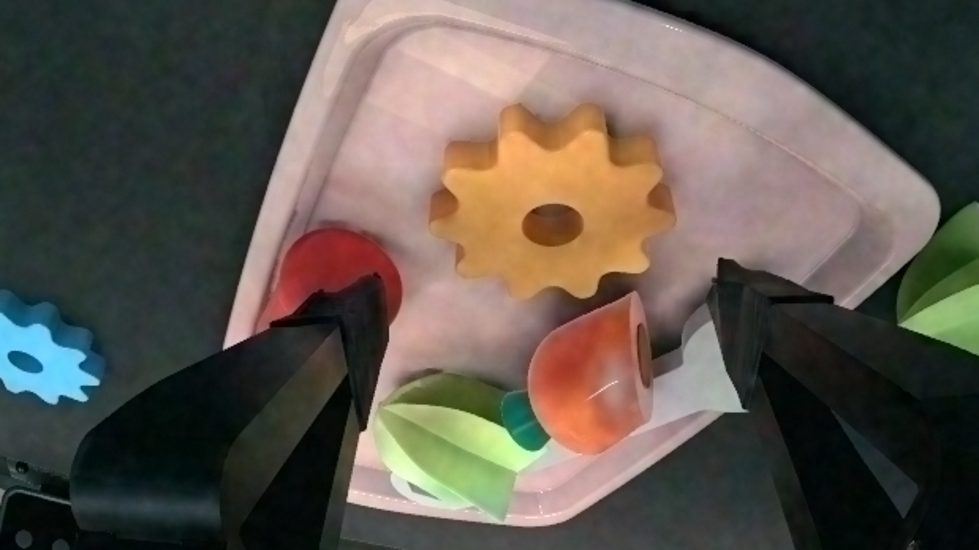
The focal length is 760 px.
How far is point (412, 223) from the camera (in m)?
0.177
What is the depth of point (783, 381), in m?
0.128
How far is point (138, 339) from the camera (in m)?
0.216
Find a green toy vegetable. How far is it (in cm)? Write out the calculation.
Location: (456, 432)
Edges: (387, 395), (518, 472)
Apparent size = sqrt((518 - 387)^2 + (472 - 395)^2) = 152 px
Actual size: about 4.5 cm
Distance = focal length * actual size / apparent size = 760 * 4.5 / 152 = 22.5 cm
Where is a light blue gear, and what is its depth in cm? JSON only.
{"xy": [11, 340], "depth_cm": 20.0}
